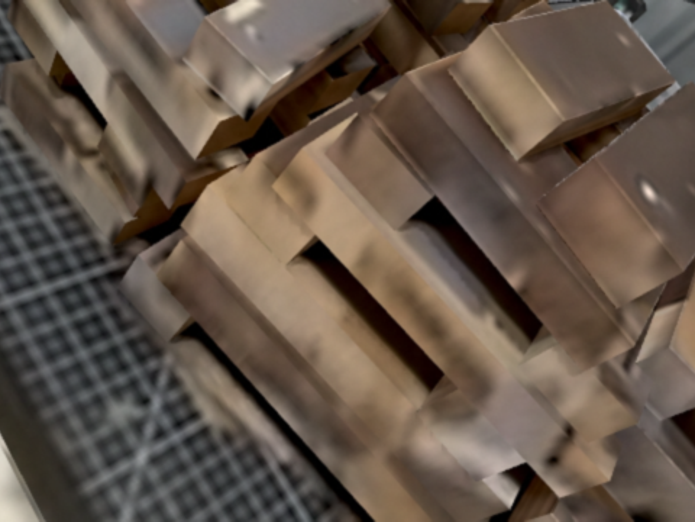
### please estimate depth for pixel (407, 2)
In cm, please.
22.4 centimeters

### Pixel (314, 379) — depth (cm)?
16.5 centimeters

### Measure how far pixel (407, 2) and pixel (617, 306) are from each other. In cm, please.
14.2 centimeters

